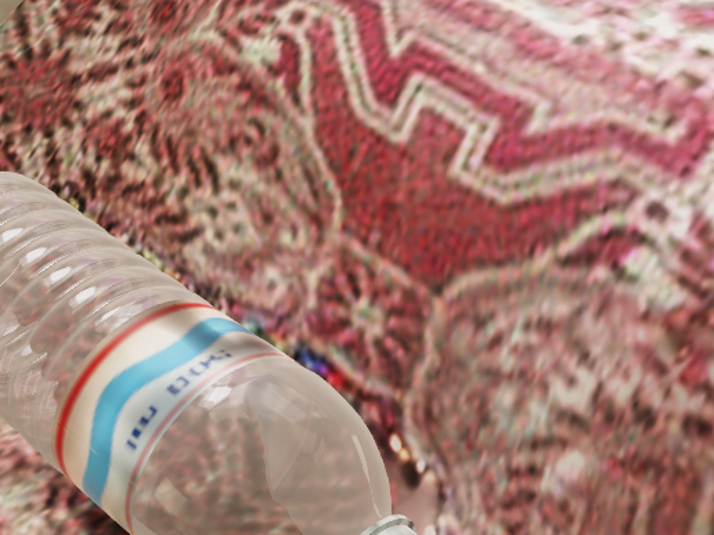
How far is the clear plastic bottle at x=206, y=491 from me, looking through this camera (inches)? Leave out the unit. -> 13.2
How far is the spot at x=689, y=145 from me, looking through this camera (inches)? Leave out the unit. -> 12.5
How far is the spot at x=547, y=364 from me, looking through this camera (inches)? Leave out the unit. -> 13.5
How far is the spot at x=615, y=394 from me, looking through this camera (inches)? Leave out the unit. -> 13.1
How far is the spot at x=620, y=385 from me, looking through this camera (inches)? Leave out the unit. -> 13.0
